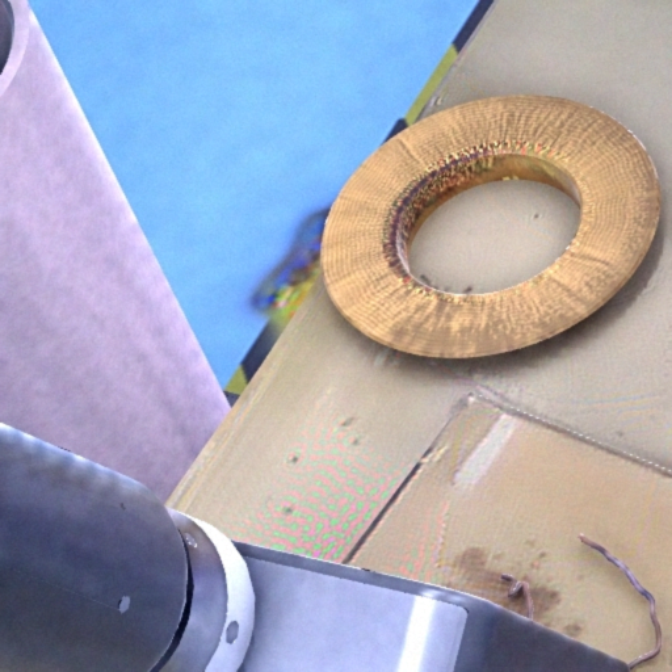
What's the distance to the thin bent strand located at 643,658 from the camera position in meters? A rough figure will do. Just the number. 0.79
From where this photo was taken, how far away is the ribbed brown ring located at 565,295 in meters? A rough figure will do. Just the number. 0.88
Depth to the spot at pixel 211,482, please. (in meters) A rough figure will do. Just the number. 0.89
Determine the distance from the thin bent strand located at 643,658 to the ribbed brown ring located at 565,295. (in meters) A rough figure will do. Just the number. 0.16
